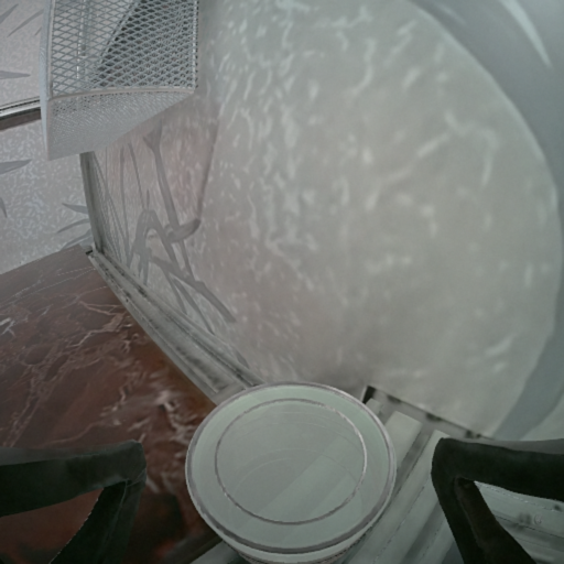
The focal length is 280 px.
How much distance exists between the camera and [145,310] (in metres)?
0.356

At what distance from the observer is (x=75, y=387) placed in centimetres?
17.1

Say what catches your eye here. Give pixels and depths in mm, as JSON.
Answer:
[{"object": "white wire basket", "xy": [127, 117], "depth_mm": 187}]

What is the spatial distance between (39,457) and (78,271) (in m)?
0.481

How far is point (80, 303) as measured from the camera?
295 millimetres

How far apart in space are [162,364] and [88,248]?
58.5cm

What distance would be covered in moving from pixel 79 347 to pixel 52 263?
38.0 cm

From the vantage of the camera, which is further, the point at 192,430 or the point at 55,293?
the point at 55,293

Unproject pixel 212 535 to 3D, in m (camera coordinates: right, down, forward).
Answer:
(-0.033, 0.119, 0.090)

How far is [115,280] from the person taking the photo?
45.1 centimetres

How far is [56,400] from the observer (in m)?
0.155

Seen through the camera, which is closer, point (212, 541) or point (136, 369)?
point (212, 541)

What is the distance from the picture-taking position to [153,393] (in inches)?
6.89

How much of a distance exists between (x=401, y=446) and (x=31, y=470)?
165 mm

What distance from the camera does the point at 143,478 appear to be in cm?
6.3

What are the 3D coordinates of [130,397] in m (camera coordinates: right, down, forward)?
(-0.109, 0.083, 0.170)

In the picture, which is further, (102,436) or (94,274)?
(94,274)

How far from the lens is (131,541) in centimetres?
7.9
